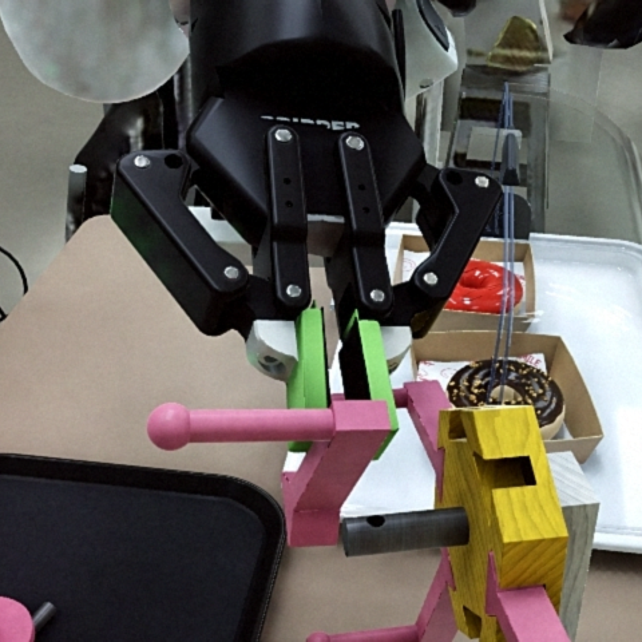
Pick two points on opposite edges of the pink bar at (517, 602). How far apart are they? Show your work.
True size ≈ 2.0 cm
Edge pixels: (492, 615), (544, 589)
Apparent size = √((544 − 492)² + (615 − 589)²) = 58 px
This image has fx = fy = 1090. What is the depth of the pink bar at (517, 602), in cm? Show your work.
Depth = focal length × true size ÷ apparent size = 1090 × 2.0 ÷ 58 = 37.6 cm
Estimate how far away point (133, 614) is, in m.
0.673
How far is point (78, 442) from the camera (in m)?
0.828
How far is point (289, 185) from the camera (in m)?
0.347
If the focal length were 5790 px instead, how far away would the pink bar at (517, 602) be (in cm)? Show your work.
Depth = focal length × true size ÷ apparent size = 5790 × 2.0 ÷ 58 = 199.7 cm
